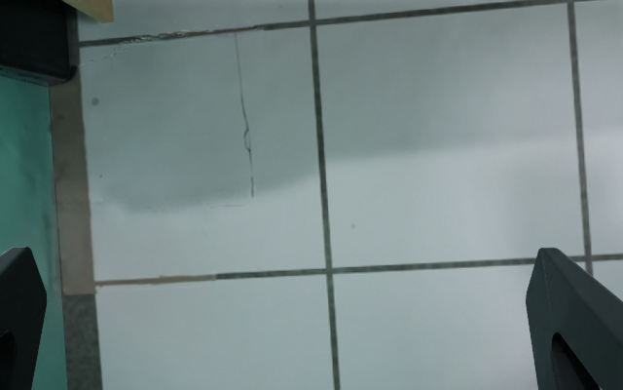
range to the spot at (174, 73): 865mm
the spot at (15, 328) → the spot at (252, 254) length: 735mm
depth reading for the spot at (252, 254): 853mm
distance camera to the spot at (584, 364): 107mm
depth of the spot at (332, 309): 841mm
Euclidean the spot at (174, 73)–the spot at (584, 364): 804mm
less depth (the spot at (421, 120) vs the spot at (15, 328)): the spot at (15, 328)
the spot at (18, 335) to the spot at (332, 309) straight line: 733mm
